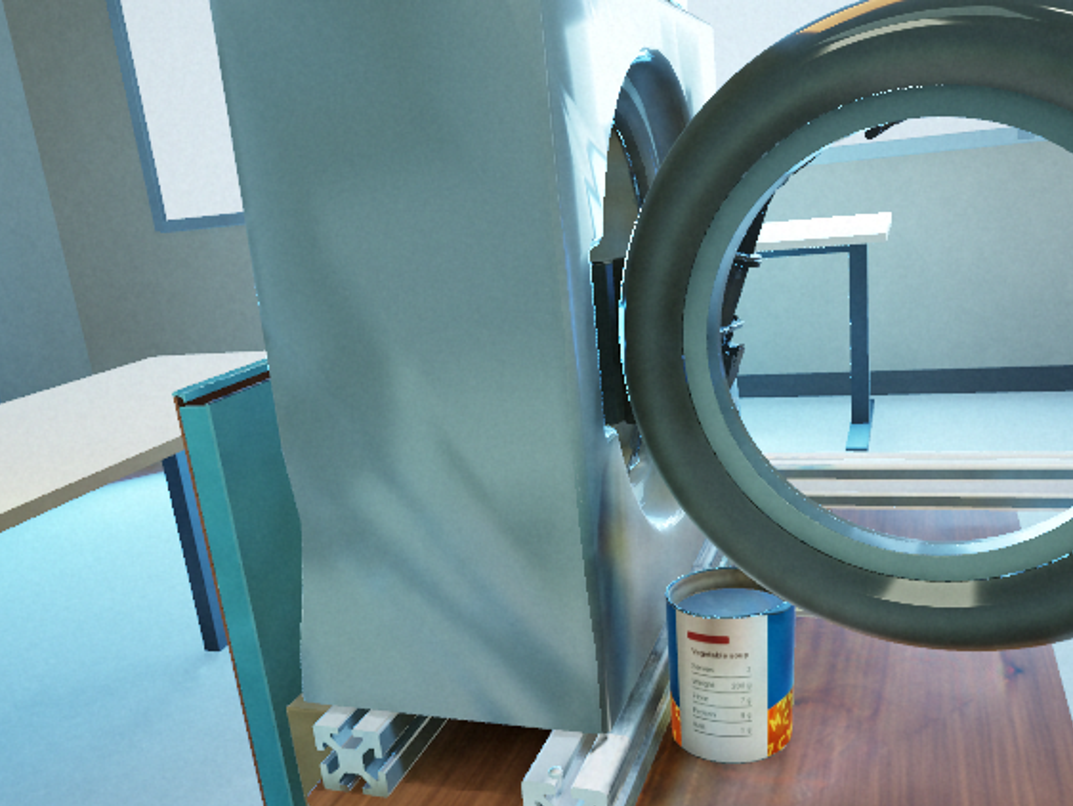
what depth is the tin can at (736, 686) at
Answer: 483 mm.
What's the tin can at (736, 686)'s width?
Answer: 62 mm.
